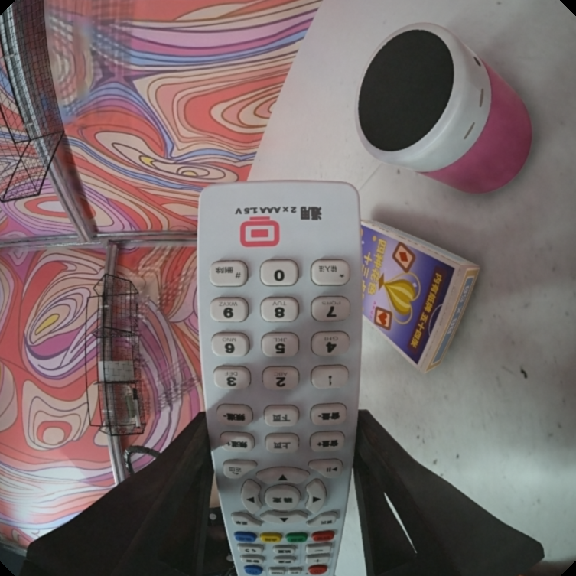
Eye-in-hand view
Q: If I drew a straight line from the white remote control at [270, 266] to point [303, 422], how long would it be?
[A] 4.9 centimeters
[B] 1.1 centimeters
[C] 2.3 centimeters
[D] 10.3 centimeters
A: A
Q: Estimate depth: the colourful card pack at [421, 280].
[A] 12.2 centimeters
[B] 19.0 centimeters
A: A
Q: Which one is more in the foreground, point [358, 569] or the black wire basket at [54, 151]?
[A] the black wire basket at [54, 151]
[B] point [358, 569]
A: B
